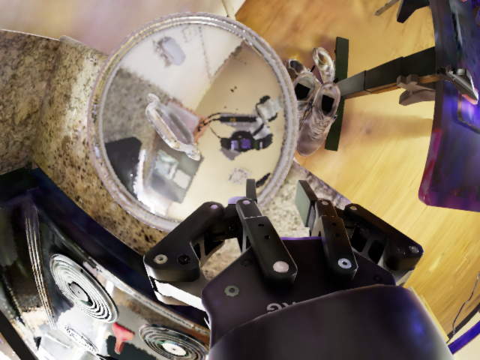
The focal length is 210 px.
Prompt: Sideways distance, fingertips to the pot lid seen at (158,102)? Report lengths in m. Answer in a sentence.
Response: The TCP must translate sideways to align with the pot lid seen at (158,102), by 0.133 meters left.

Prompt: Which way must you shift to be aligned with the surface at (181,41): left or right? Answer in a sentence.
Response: Aligning the TCP with the surface at (181,41) requires a shift to the left.

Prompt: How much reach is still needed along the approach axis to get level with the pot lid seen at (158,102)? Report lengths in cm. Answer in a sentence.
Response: The axial distance from the jaws to the pot lid seen at (158,102) is 10.6 centimeters.

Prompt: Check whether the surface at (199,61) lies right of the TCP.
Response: no

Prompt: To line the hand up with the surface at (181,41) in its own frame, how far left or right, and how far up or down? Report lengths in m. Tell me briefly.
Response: Move the gripper 0.107 meters left and 0.149 meters up.

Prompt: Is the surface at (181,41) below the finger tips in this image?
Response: No.

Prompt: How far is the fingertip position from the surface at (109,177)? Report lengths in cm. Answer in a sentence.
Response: From the end effector fingertips to the surface at (109,177) it is 27.3 centimeters.

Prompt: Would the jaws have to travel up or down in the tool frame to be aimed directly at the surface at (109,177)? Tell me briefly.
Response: It's down.

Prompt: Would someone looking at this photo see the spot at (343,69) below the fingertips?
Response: No.

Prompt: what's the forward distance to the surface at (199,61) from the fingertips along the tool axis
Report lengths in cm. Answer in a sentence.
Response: Depth-wise, along the approach, the surface at (199,61) lies in front of the fingers by 11.5 centimeters.

